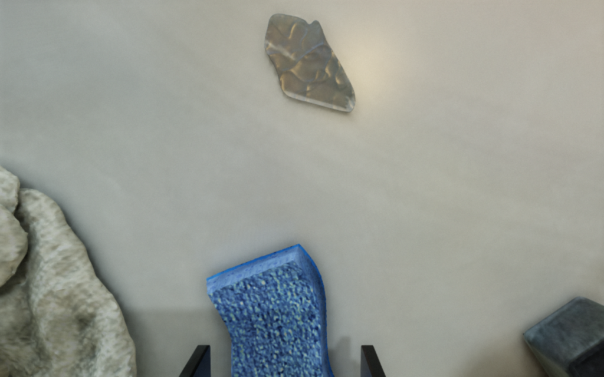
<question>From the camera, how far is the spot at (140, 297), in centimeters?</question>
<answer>About 18.3 cm.</answer>
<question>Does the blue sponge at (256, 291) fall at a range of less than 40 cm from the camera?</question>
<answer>yes</answer>
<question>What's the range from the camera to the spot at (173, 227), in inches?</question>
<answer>About 7.1 in.</answer>
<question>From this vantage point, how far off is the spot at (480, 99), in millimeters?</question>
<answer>About 179 mm from the camera.</answer>
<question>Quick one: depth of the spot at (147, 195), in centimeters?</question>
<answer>Close to 17.9 cm.</answer>
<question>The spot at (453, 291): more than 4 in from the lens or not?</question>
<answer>yes</answer>
